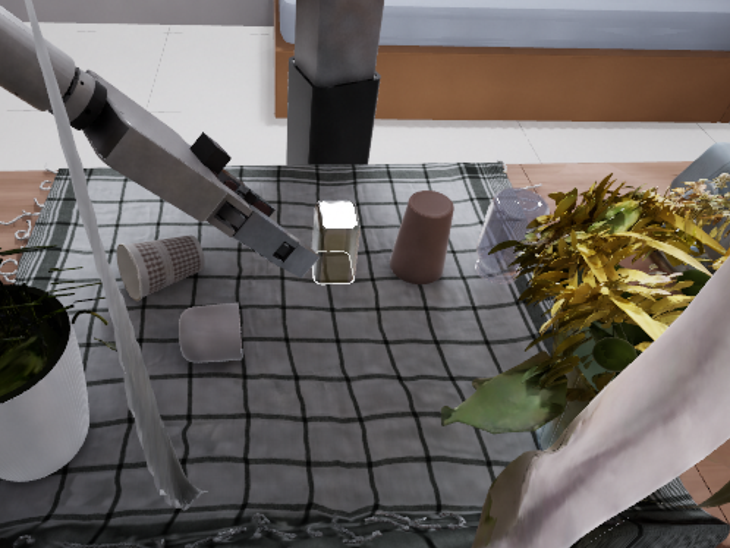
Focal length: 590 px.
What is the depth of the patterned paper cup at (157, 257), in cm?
76.8
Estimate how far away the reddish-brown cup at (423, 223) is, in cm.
78.3
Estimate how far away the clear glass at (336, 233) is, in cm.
78.0
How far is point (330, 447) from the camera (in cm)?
62.5
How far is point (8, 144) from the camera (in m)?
2.315
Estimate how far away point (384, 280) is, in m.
0.804
